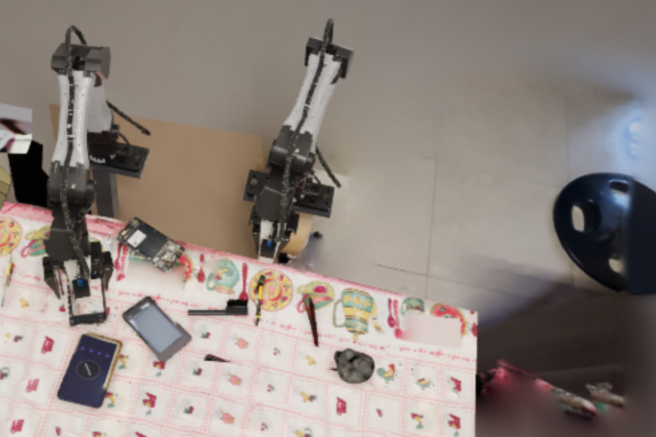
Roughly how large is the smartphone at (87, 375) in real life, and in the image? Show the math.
Physical size ~ 15.0 cm
Edge pixels: (77, 404), (102, 335)
Size in the image = sqrt((102 - 77)**2 + (404 - 335)**2) = 73 px
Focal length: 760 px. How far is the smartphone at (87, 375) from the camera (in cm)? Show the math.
Depth = focal length * physical size / size in the image = 760 * 15.0 / 73 = 156.2 cm
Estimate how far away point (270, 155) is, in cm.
149.3
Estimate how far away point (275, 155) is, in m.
1.478
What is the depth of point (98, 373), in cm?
152.5
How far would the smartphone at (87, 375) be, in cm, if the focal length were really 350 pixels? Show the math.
Depth = focal length * physical size / size in the image = 350 * 15.0 / 73 = 71.9 cm
